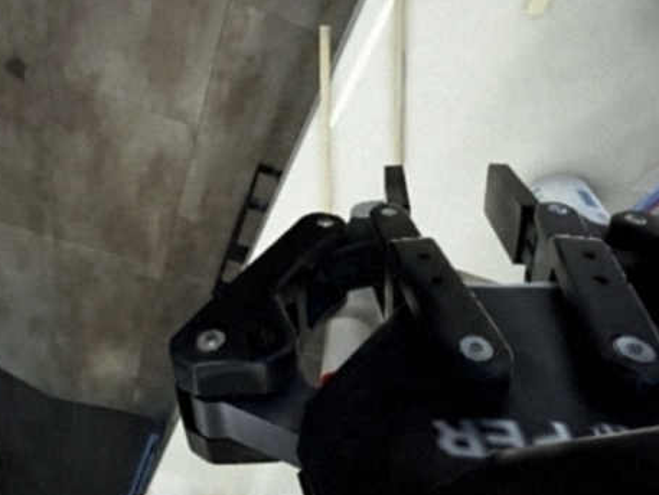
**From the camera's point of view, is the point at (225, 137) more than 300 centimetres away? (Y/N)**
N

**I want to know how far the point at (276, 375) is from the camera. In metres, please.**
I'd say 0.083 metres.

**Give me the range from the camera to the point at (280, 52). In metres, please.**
Somewhere near 1.133 metres.

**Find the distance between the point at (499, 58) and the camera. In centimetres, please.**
Close to 27.2 centimetres.

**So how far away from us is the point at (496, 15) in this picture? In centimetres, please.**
I'd estimate 24.9 centimetres.

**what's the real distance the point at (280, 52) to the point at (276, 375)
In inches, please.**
About 47.9 inches apart.

